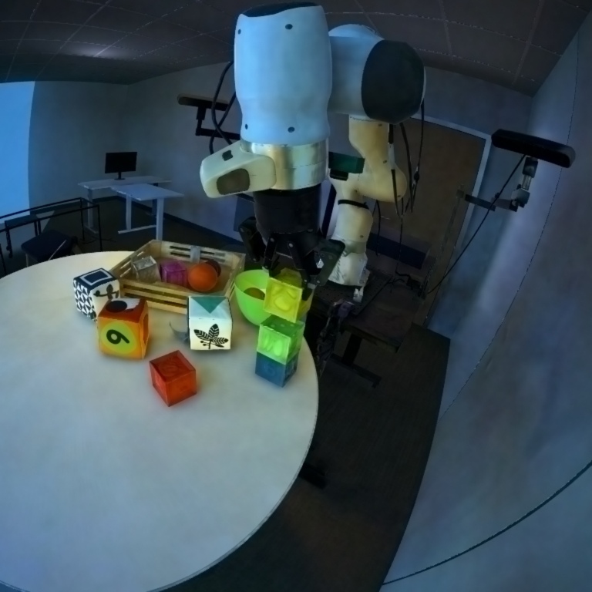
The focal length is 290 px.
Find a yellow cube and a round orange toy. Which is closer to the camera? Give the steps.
Yellow cube: at (280, 287), depth ≈ 39.8 cm
Round orange toy: at (205, 279), depth ≈ 65.4 cm
Compare the depths: 39.8 < 65.4
Answer: yellow cube
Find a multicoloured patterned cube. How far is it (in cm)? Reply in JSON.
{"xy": [122, 340], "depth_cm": 42.1}
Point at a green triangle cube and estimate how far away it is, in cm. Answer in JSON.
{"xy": [210, 319], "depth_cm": 47.3}
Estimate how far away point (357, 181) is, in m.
0.785
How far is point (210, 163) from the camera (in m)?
0.256
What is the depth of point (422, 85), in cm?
21.8
